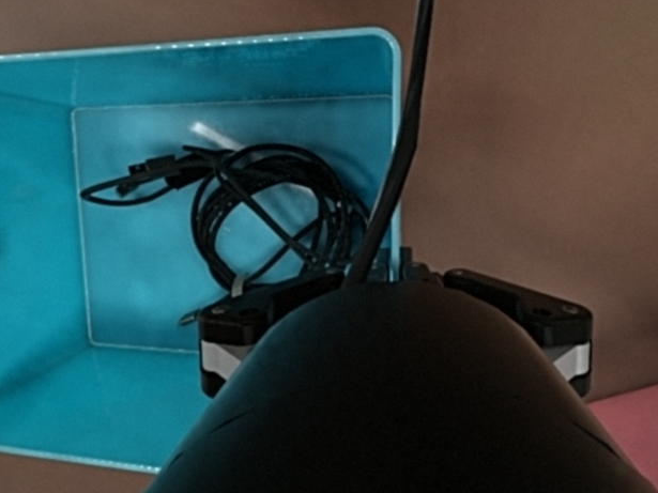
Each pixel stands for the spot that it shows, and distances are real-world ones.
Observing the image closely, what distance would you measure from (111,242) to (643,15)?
499 millimetres

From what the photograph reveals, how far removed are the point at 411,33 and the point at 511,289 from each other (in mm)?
249

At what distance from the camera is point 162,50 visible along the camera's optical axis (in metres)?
0.178

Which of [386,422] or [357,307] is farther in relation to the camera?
[357,307]

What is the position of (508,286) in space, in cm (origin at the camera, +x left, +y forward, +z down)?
(-7.2, 12.1, 1.4)

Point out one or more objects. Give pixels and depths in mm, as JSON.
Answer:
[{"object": "black cable", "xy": [180, 176], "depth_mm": 292}]

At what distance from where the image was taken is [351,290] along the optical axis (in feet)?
0.219

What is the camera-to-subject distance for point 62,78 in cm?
24.0

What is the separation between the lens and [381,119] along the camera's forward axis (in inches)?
9.33

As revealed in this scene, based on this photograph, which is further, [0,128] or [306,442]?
[0,128]

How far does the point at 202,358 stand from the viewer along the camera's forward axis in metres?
0.124

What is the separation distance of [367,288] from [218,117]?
0.871 feet

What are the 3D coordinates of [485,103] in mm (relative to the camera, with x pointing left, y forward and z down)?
(-142, 251, -128)

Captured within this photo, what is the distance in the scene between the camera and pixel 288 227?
285 millimetres

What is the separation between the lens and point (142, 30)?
34.1 cm

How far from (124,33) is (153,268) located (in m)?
0.239

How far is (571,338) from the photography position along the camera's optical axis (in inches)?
3.72

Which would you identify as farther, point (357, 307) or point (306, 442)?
point (357, 307)
